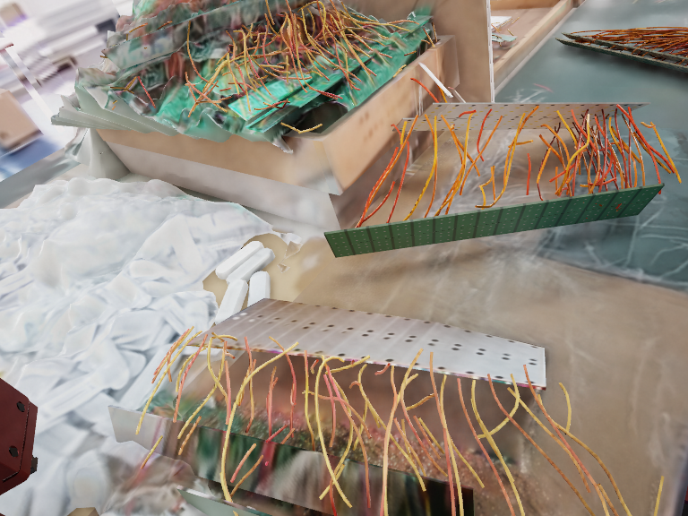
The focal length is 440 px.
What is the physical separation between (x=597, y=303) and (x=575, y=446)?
0.118 metres

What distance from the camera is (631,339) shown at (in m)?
0.294

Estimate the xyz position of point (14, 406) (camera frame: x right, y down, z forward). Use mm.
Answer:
(-149, 67, 213)

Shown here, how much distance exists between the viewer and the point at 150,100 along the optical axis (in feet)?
1.636

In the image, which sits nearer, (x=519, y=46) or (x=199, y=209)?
(x=199, y=209)

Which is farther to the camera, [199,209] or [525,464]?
[199,209]

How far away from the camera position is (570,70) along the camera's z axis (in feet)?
2.042

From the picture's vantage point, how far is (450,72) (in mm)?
520

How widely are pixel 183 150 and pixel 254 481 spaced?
16.74 inches

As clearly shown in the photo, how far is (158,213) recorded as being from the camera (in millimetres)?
506

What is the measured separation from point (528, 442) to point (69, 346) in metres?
0.395

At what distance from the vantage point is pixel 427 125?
44.6 centimetres

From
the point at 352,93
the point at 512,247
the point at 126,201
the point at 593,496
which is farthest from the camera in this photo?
the point at 126,201

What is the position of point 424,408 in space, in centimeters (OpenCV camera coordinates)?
(5.6, 10.4, 30.2)

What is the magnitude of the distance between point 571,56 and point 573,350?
0.550 m

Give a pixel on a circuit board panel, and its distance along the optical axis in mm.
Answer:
(420, 237), 378 mm

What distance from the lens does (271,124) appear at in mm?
393

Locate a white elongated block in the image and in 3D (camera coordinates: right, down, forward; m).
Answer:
(237, 274), at (-0.106, 0.017, 0.456)

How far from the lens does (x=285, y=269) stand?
1.485 ft
